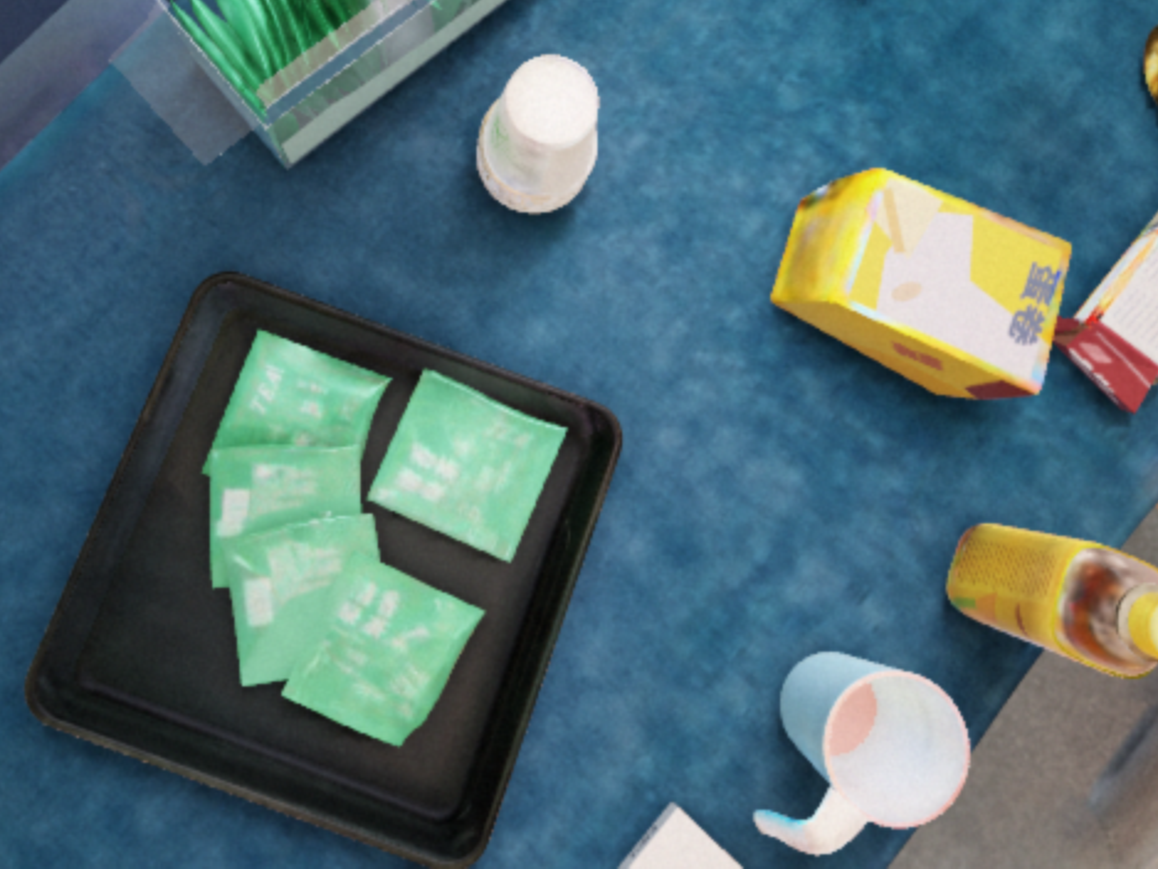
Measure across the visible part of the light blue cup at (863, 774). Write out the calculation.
True span: about 8.9 cm
Opposite edges: (850, 838), (888, 666)
Span in pixels = sqrt((888 - 850)^2 + (838 - 666)^2) = 176 px
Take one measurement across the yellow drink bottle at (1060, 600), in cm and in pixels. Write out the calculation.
True span: about 5.9 cm
Opposite edges: (1042, 646), (1084, 541)
Span in pixels = sqrt((1084 - 1042)^2 + (646 - 541)^2) = 113 px
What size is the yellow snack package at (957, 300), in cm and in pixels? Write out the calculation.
True span: about 16.5 cm
Opposite edges: (790, 234), (1051, 337)
Span in pixels = sqrt((1051 - 790)^2 + (337 - 234)^2) = 281 px
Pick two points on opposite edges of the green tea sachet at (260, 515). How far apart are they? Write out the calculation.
True span: about 8.6 cm
Opposite edges: (209, 515), (355, 515)
Span in pixels = 355 - 209 = 146 px
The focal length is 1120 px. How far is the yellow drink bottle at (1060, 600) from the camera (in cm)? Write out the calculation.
Depth = focal length * true span / span in pixels = 1120 * 5.9 / 113 = 58.5 cm
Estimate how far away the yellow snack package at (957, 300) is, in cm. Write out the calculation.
Depth = focal length * true span / span in pixels = 1120 * 16.5 / 281 = 65.8 cm
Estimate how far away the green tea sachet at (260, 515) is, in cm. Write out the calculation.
Depth = focal length * true span / span in pixels = 1120 * 8.6 / 146 = 66.0 cm
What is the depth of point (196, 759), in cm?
63.0
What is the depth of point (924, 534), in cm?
70.7
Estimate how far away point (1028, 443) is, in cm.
72.1
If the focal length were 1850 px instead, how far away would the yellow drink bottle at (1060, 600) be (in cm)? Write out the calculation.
Depth = focal length * true span / span in pixels = 1850 * 5.9 / 113 = 96.6 cm
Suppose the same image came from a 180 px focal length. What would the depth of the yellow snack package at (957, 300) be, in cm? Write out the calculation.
Depth = focal length * true span / span in pixels = 180 * 16.5 / 281 = 10.6 cm
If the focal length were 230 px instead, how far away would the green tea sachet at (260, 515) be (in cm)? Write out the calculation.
Depth = focal length * true span / span in pixels = 230 * 8.6 / 146 = 13.5 cm
